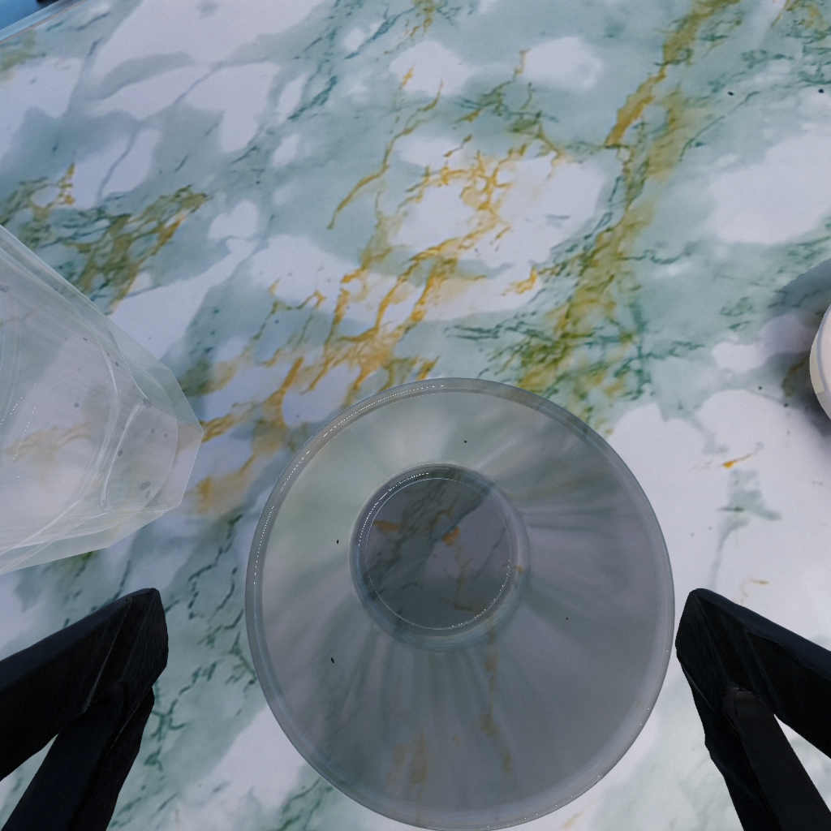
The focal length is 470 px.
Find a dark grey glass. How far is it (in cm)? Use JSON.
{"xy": [529, 604], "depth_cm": 13.7}
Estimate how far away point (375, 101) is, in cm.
19.5
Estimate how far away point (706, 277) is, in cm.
17.8
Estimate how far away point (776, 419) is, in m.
0.167
